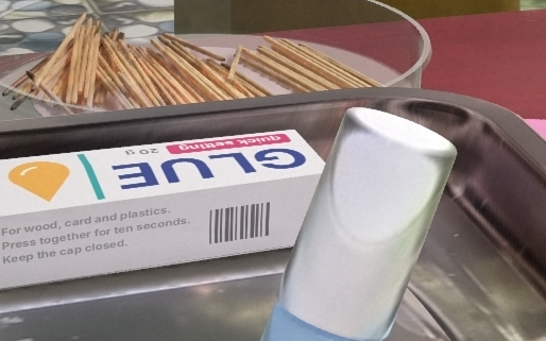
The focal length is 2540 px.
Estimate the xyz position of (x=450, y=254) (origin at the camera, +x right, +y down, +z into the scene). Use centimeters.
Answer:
(4.8, 2.3, 69.0)

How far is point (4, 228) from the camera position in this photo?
0.662 meters

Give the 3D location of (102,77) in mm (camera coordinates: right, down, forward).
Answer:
(-55, -30, 816)

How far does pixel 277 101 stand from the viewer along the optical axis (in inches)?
29.44

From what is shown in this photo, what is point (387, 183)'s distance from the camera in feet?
1.602

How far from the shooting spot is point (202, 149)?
0.705 metres

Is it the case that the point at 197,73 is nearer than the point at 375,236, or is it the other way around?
the point at 375,236

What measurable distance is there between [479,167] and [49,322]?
146mm

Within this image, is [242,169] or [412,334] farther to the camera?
[242,169]

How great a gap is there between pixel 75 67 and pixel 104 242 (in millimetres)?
160

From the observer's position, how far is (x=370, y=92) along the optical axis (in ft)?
2.477

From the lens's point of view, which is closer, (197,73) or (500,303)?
(500,303)

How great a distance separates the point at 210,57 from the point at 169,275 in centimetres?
18.6

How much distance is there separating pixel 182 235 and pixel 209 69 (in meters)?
0.144

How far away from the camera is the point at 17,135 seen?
0.724 metres

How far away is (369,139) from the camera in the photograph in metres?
0.488

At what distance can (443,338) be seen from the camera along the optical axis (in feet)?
2.043
